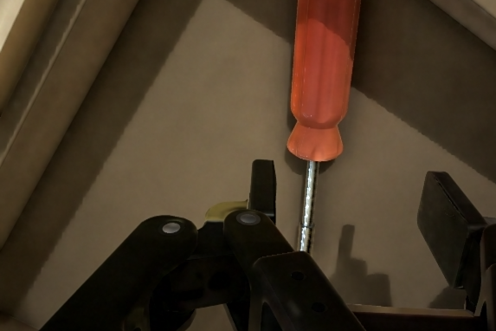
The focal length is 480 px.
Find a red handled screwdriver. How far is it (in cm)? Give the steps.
Position in the image: (325, 44)
Edge pixels: (292, 113), (343, 118)
Span in pixels = √((343 - 292)² + (118 - 113)²) = 51 px
True span ≈ 2.6 cm
Depth = focal length × true span / span in pixels = 480 × 2.6 / 51 = 24.5 cm
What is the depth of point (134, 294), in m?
0.09
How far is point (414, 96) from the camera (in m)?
0.27
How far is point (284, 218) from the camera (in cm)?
29.9
